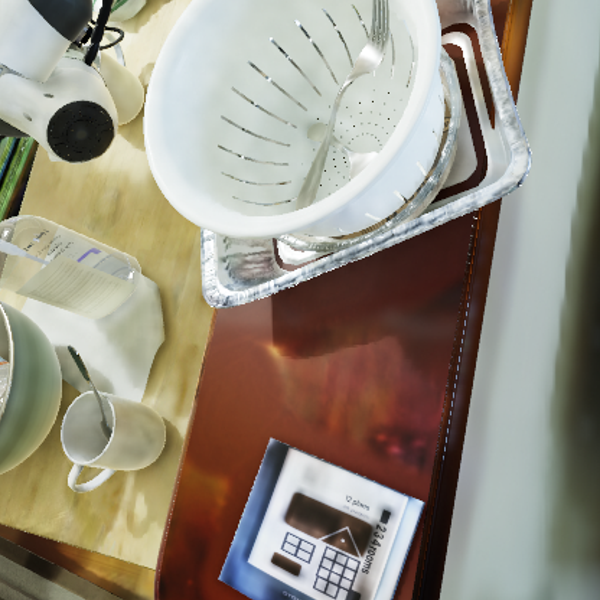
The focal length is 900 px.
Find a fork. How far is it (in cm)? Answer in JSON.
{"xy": [310, 189], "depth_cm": 79.5}
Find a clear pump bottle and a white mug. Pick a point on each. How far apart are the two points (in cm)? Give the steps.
Clear pump bottle: pixel (51, 250), depth ≈ 103.2 cm
White mug: pixel (123, 447), depth ≈ 99.7 cm
Gap across the image ≈ 23.9 cm
Depth gap = 103.2 - 99.7 = 3.5 cm
Distance = √(gap across the image² + depth gap²) = √(23.9² + 3.5²) = 24.2 cm
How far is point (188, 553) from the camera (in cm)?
81.7
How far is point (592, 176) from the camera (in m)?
1.258
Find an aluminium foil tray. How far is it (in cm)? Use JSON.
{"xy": [238, 284], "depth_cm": 82.1}
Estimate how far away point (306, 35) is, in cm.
85.2
